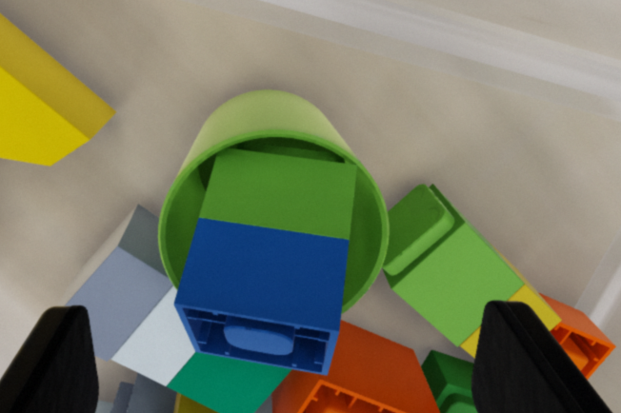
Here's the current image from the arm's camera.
up-down alignment to point 325,192, tool frame (millimetres; use signs: + is down): -16
point 198,327 camera depth (millimetres): 121
gripper line to point 198,327, vertical (wrist cam) (millimetres; positive means down): 14
lateral correction for point 428,318: right
gripper advance to level with point 428,318 (millimetres): 57
